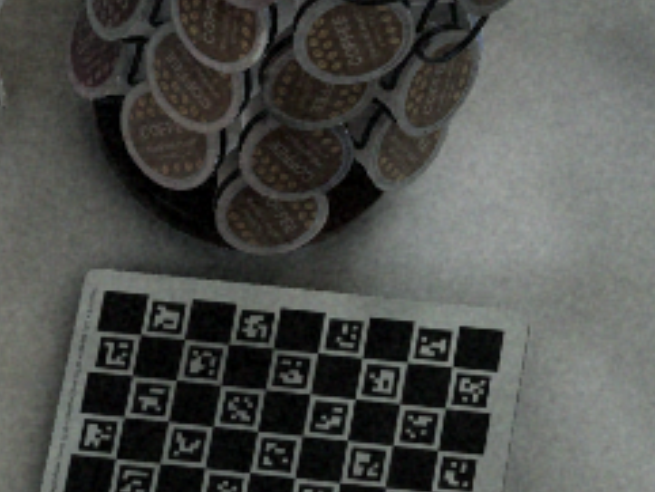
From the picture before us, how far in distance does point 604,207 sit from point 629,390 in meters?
0.090

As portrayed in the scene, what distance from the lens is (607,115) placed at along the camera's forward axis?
2.277 m

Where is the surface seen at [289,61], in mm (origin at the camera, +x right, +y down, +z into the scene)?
(-16, -77, 2043)

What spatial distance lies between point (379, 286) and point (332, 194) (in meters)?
0.047

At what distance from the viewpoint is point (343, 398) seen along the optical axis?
214.3cm

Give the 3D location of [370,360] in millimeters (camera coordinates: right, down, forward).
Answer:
(19, 50, 2150)

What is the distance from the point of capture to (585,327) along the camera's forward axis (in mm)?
2230

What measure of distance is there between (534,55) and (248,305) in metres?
0.207

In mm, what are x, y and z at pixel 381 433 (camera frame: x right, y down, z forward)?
(24, 81, 2133)

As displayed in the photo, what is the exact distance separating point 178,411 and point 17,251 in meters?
0.108

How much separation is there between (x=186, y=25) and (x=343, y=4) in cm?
8.3

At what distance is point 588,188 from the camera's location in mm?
2259

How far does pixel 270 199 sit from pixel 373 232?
91mm

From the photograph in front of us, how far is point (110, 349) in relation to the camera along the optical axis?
2166 mm

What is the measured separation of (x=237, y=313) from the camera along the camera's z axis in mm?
2167

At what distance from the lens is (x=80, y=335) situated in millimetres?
2171

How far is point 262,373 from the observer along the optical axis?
2.152m

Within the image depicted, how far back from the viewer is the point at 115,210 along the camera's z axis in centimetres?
220.7
